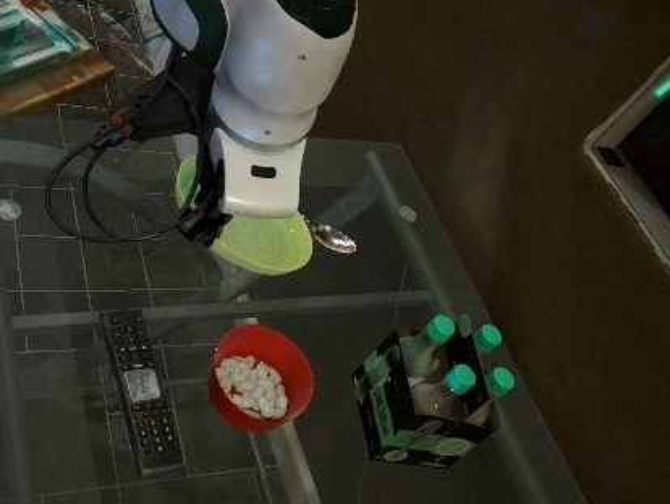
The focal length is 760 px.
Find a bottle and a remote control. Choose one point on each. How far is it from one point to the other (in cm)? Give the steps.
Bottle: pixel (441, 402), depth: about 80.3 cm
Remote control: pixel (128, 365), depth: about 80.0 cm
Offset across the image: about 33.1 cm
Depth offset = 80.3 - 80.0 = 0.3 cm
Straight-line distance = sqrt(offset across the image^2 + depth offset^2) = sqrt(33.1^2 + 0.3^2) = 33.1 cm
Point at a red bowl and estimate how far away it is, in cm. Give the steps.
Location: (241, 345)
Edge pixels: (244, 430), (277, 330)
Apparent size = sqrt((277 - 244)^2 + (430 - 330)^2) = 105 px
Actual size: about 12.0 cm
Depth = focal length * actual size / apparent size = 760 * 12.0 / 105 = 86.9 cm
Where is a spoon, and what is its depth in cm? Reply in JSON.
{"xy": [342, 240], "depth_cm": 107.1}
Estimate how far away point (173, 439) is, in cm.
76.8
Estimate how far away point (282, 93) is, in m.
0.560
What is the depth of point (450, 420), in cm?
81.3
